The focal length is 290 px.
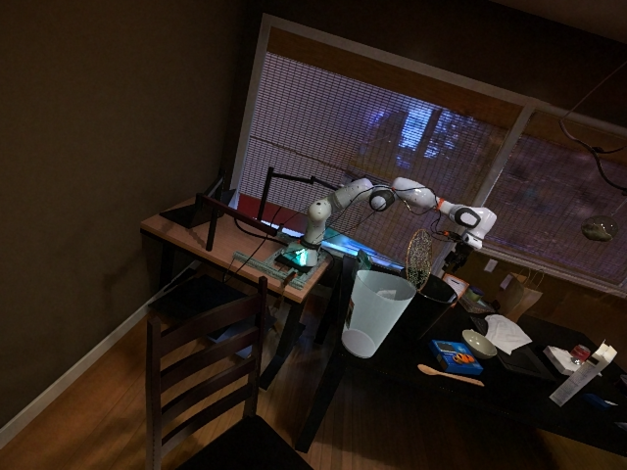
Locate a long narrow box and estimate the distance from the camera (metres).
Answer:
(577, 383), 1.241 metres

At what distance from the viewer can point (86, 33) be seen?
102.1cm

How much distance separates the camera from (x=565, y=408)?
1.281m

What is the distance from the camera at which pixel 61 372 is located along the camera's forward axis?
1.436 metres

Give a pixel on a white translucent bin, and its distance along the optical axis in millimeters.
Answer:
[378,314], 1096 millimeters

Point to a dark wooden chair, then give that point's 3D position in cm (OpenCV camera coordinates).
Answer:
(249,440), at (-23.8, 76.0, 108.3)

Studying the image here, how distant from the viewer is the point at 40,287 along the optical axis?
3.829ft

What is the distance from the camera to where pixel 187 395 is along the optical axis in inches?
34.60

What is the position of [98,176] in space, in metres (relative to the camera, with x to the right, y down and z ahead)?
(-0.936, -0.254, 1.273)

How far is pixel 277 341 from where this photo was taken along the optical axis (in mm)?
2176

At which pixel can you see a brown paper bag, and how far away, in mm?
(526,295), 1731 mm

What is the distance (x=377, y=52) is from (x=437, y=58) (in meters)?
0.418

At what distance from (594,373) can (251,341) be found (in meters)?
1.394

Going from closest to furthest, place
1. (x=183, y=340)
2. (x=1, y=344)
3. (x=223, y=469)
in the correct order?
1. (x=183, y=340)
2. (x=223, y=469)
3. (x=1, y=344)

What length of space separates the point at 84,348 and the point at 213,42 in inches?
75.01

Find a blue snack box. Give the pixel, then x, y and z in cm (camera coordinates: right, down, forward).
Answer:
[454, 352], at (64.8, 54.0, 134.9)

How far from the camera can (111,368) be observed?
163.3cm

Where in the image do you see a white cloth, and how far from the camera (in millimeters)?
(506, 331), 1591 millimeters

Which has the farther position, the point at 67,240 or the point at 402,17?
the point at 402,17

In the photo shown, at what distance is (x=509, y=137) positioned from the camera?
7.067 feet

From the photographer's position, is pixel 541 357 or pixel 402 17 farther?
pixel 402 17

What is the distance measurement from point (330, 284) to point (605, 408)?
1.911 m

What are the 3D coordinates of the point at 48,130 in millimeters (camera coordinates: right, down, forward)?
(-905, -356, 999)
